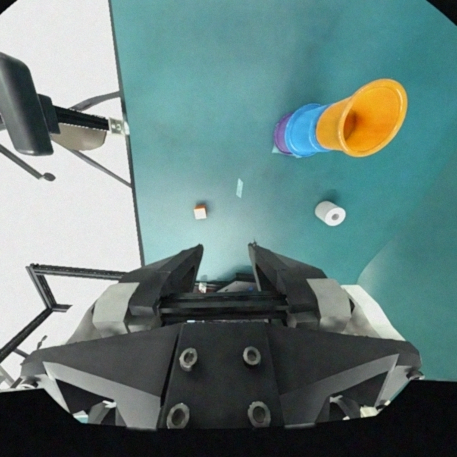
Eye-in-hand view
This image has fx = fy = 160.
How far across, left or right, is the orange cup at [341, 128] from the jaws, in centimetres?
right: 11.1

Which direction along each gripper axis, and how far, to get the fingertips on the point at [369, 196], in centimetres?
right: 35.3, down: 2.1, forward: 24.6

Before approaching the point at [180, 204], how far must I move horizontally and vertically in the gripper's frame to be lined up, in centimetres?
left: 10.9, down: 3.9

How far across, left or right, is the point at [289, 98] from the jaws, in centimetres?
right: 12.3

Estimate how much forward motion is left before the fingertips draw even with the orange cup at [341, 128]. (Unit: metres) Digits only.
0.040

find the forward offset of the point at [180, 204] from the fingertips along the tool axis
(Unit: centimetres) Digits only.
24.5

